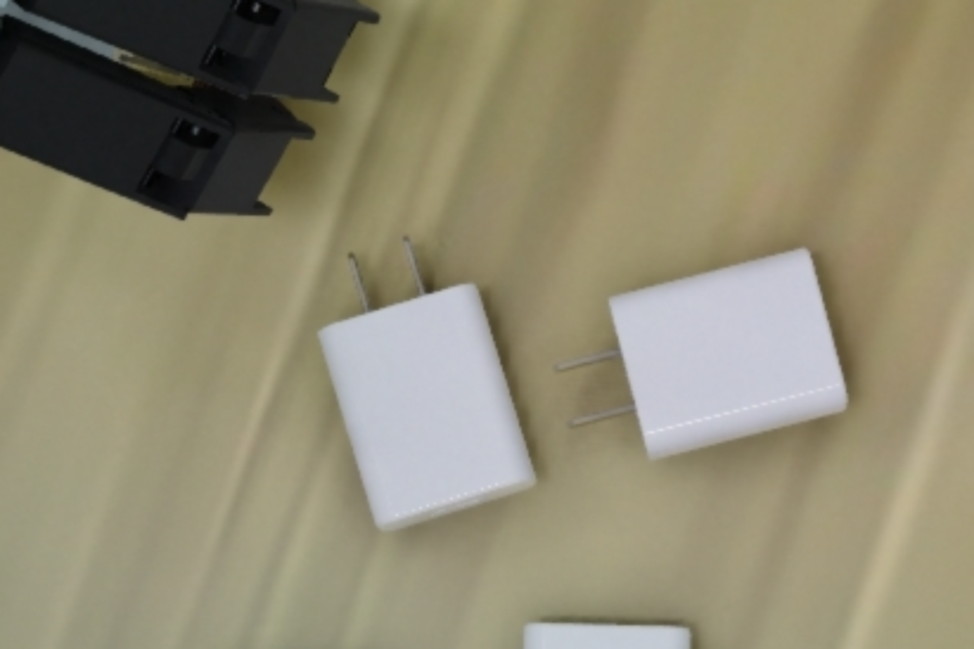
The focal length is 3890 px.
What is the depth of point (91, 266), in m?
0.880
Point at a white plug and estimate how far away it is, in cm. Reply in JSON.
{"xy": [674, 351], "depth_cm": 85.4}
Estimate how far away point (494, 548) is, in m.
0.872
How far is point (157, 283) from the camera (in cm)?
88.0
